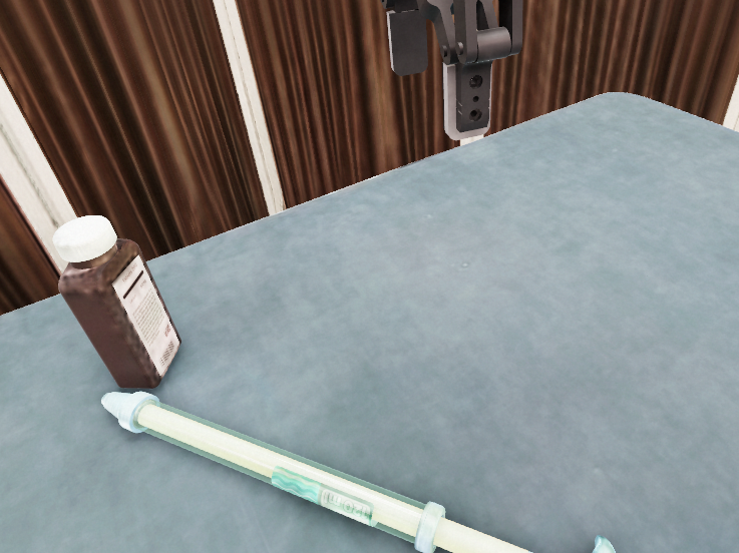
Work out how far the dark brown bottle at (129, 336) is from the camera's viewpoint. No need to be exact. Looks like 46 centimeters.
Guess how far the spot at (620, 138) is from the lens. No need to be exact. The camera is 76 centimeters from the spot at (620, 138).
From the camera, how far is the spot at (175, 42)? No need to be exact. 98 centimeters, roughly.
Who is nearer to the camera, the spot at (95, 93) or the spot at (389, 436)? Should be the spot at (389, 436).
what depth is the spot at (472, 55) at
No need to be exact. 20 centimeters from the camera.
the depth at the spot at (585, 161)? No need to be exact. Around 72 centimeters.
